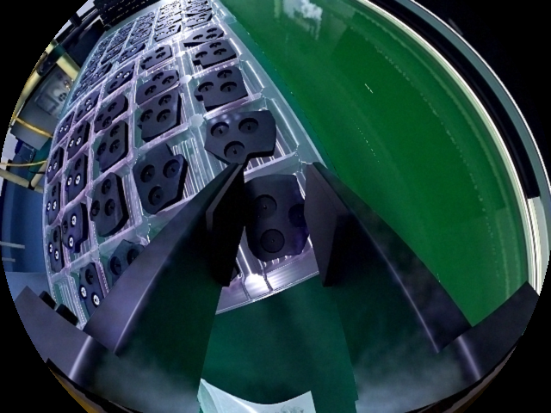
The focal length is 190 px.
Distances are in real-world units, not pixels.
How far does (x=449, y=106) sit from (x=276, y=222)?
0.839ft

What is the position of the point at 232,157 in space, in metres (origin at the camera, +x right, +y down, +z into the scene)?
(-0.027, -0.031, 0.116)

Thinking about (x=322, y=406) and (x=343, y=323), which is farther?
(x=322, y=406)

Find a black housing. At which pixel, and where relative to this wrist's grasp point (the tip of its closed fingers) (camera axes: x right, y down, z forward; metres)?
[217, 83], offset (-0.046, -0.089, 0.029)

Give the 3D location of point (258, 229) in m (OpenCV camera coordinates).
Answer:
(-0.009, 0.012, 0.102)

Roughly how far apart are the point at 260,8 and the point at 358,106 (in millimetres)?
257

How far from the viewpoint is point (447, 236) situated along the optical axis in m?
0.111

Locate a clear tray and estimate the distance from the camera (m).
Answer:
(226, 16), 0.163 m

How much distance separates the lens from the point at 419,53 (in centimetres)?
16.9

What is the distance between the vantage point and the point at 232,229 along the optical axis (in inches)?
2.68

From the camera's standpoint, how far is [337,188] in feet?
0.188

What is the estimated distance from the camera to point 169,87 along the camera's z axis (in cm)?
12.9

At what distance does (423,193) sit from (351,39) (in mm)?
208

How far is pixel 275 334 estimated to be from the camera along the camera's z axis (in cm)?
9.8

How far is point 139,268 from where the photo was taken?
25 mm

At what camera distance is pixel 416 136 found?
0.131m

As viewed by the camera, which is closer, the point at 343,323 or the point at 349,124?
the point at 343,323

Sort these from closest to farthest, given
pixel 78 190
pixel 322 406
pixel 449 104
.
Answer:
pixel 322 406
pixel 78 190
pixel 449 104

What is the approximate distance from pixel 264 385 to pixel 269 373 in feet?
0.041
